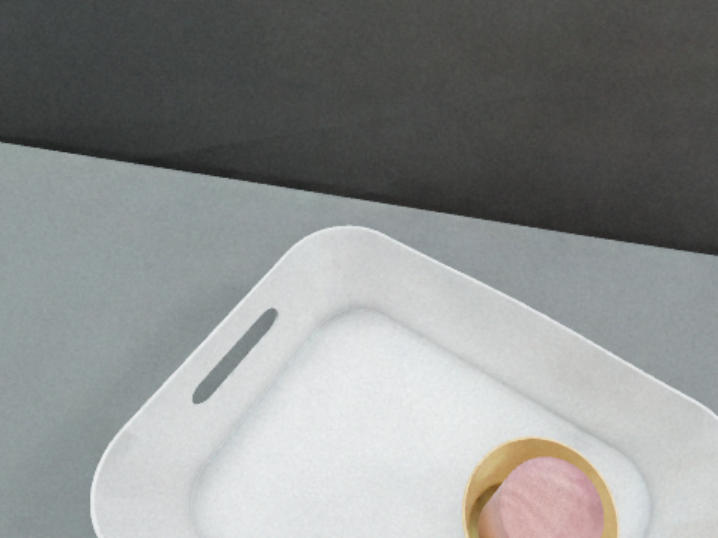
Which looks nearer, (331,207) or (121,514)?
(121,514)

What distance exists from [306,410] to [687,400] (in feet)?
0.767

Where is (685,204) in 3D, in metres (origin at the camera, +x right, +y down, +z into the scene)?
(0.281, -0.055, 0.384)

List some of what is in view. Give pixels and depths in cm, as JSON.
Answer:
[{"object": "pink cylinder", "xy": [556, 505], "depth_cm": 18.4}]

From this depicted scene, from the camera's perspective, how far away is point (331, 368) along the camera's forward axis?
0.346 meters

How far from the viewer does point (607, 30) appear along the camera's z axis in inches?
11.68

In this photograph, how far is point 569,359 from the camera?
0.266 metres

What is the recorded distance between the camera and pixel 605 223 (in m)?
0.427

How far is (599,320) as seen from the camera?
34.7 centimetres

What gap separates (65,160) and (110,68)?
0.333ft

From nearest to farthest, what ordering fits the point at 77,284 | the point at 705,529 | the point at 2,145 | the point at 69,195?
the point at 705,529, the point at 77,284, the point at 69,195, the point at 2,145

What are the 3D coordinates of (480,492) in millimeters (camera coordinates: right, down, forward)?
(77, 140, 281)

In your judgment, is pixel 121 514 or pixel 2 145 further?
pixel 2 145

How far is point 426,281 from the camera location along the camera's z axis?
0.993 ft

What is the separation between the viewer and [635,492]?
0.904ft

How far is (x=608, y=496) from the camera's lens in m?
0.213

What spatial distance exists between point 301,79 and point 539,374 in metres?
0.279

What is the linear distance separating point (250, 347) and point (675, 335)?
1.048ft
